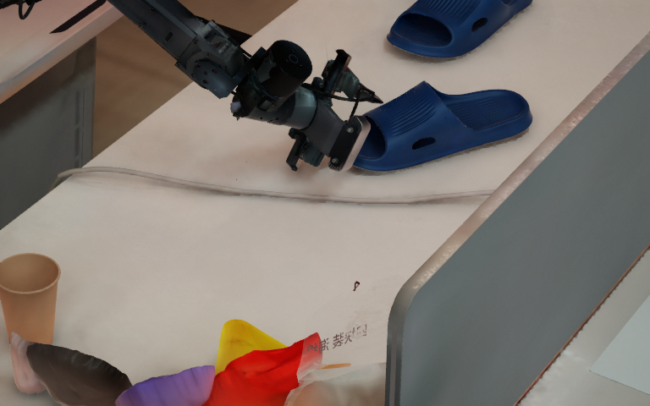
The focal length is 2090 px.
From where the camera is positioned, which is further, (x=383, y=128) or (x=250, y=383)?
(x=383, y=128)

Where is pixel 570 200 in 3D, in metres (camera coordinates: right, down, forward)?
(0.272, -0.003, 2.315)

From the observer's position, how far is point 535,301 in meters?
2.321

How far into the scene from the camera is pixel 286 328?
2.503 m

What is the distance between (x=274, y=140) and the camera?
9.295 feet

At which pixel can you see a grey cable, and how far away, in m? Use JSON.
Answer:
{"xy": [396, 200], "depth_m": 2.716}

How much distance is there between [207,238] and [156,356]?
24.0cm

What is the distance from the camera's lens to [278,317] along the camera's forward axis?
252.0cm

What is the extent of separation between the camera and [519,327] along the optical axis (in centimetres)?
230.2

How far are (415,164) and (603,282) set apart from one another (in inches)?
14.72

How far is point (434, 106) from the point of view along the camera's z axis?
2.773 m

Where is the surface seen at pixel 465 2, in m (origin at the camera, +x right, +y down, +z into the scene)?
(0.204, -0.290, 3.029)

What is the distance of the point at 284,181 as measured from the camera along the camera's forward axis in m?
2.755

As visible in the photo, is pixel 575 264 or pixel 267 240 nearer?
pixel 575 264

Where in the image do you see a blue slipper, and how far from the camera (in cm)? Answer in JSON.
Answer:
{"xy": [493, 116], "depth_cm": 285.2}

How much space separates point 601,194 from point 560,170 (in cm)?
16.1

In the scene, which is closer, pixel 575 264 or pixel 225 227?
pixel 575 264

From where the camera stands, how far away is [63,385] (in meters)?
2.344

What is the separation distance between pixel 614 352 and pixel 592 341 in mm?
32
